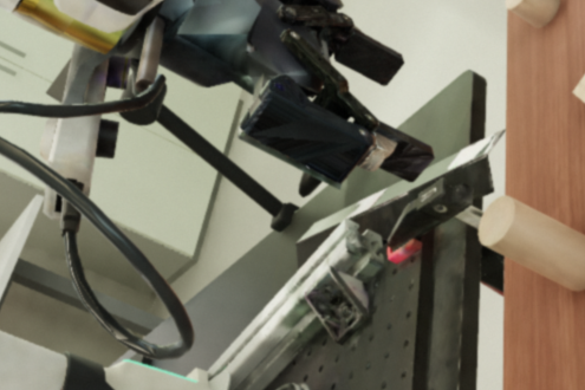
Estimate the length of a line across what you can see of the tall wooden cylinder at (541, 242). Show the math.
Actual span ≈ 3.1 cm
Opposite edges: (529, 268), (554, 218)
Apparent span = √((554 - 529)² + (268 - 218)²) = 56 px
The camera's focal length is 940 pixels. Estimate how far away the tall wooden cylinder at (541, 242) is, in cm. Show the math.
Distance = focal length · actual span / apparent span = 940 · 3.1 / 56 = 52.0 cm
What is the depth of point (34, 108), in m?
0.34
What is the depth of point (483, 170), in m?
0.74
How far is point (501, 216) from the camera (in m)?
0.53
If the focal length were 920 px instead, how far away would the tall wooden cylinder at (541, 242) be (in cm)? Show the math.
Distance = focal length · actual span / apparent span = 920 · 3.1 / 56 = 50.9 cm
